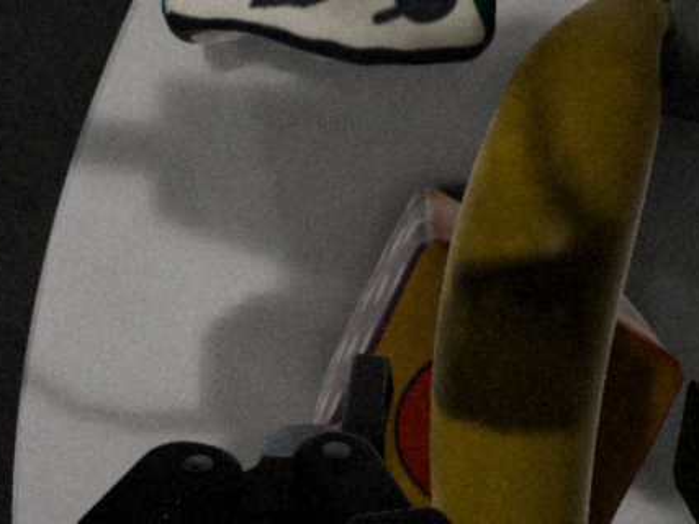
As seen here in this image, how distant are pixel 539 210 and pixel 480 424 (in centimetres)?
4.5

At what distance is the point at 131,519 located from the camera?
10.2 centimetres

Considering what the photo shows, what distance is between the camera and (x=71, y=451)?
1.026 feet

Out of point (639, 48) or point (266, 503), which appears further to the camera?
point (639, 48)

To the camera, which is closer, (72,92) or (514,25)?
(514,25)

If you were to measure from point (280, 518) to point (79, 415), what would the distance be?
0.700ft

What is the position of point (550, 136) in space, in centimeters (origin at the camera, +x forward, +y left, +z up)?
(17.0, -4.0, 2.5)

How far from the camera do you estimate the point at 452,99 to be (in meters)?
0.274

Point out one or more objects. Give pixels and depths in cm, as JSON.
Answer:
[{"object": "yellow banana", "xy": [552, 203], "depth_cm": 16.8}]

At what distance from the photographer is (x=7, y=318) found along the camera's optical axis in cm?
109.9

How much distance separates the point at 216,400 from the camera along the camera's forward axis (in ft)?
1.001

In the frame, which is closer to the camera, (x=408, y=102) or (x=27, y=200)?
(x=408, y=102)

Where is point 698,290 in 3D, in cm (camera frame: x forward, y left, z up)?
(28.7, -11.5, -0.9)

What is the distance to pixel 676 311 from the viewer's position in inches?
11.38

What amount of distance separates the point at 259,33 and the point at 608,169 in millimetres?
84

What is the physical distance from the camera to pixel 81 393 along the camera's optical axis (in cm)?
30.7

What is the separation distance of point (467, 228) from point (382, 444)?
63 mm

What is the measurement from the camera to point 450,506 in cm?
18.5
